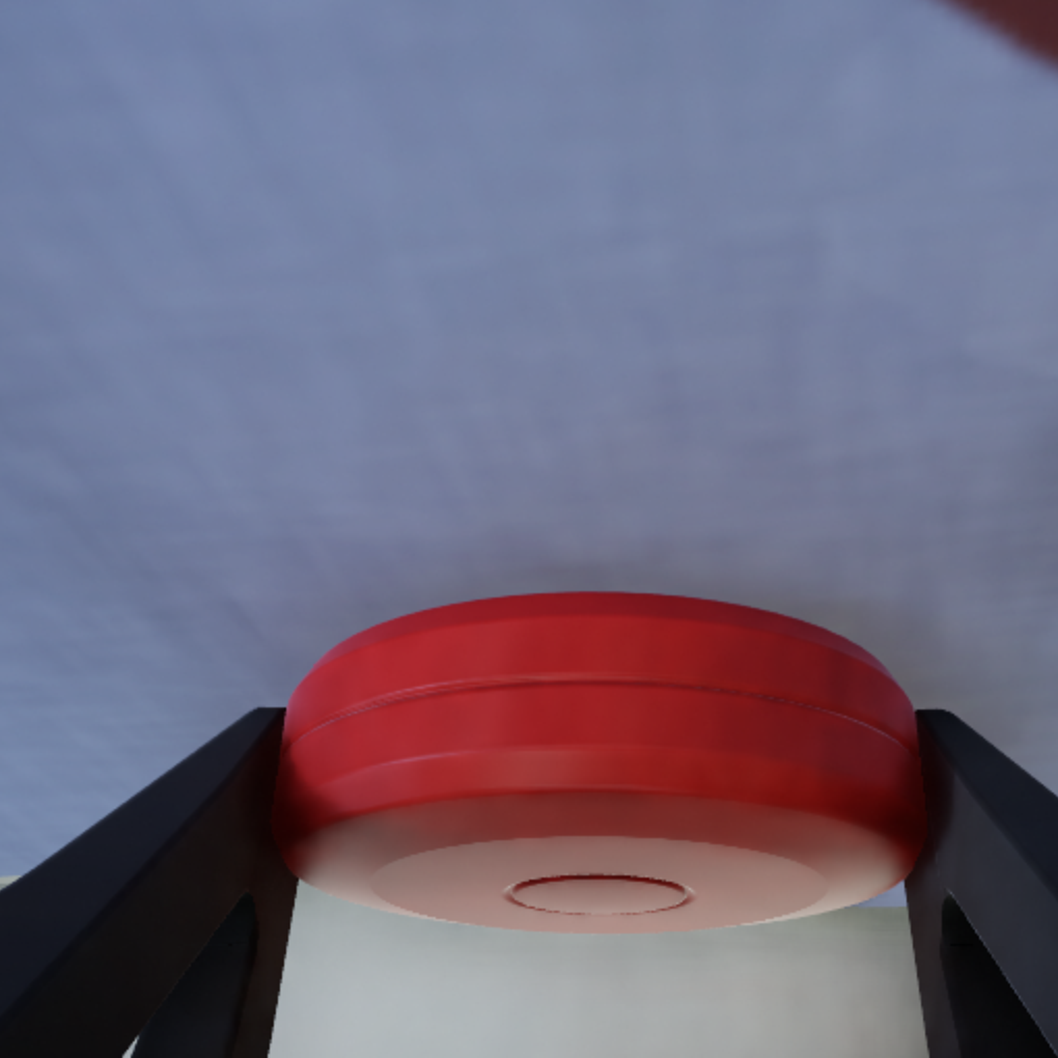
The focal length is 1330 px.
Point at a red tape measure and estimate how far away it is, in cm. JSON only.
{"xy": [629, 797], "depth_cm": 8.6}
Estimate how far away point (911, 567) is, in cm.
9.8
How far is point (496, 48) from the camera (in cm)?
6.1
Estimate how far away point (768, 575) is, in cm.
9.9
